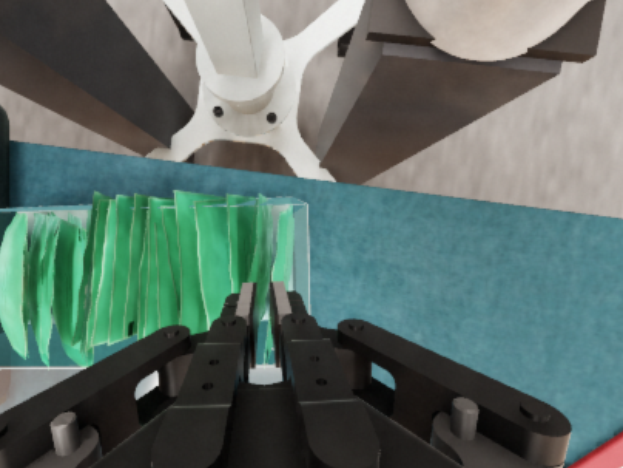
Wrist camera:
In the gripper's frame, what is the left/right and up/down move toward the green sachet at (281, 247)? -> 11 millimeters right, then 13 millimeters up
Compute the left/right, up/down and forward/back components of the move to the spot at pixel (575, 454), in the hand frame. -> 257 millimeters right, then 170 millimeters down, then 77 millimeters forward
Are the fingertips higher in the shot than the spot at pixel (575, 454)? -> yes
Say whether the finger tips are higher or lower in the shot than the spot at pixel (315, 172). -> lower
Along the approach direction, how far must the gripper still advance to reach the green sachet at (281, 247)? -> about 55 millimeters
